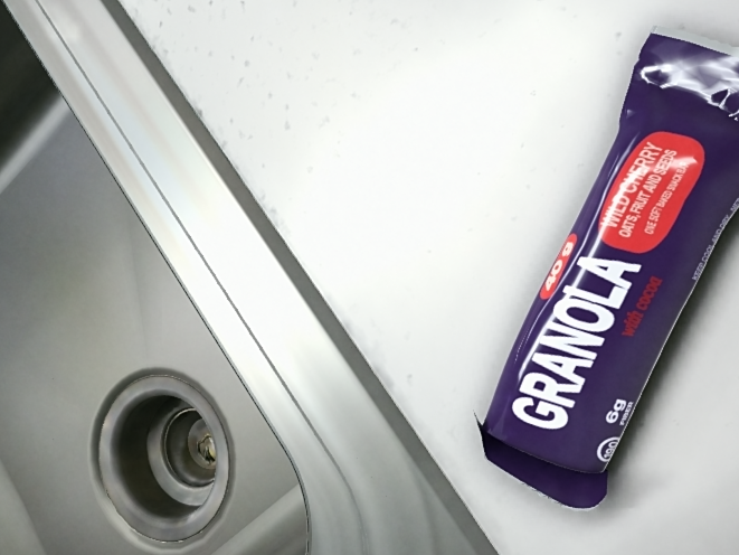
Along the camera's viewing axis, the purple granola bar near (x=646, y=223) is 0.171 m out.
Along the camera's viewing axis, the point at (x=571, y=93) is 0.199 m out.
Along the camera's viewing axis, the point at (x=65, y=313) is 0.479 m out.
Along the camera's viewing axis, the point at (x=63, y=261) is 0.480 m out.
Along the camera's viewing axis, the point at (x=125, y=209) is 0.456 m out.
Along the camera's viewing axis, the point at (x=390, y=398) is 0.224 m out.
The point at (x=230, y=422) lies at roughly 0.415 m from the camera.
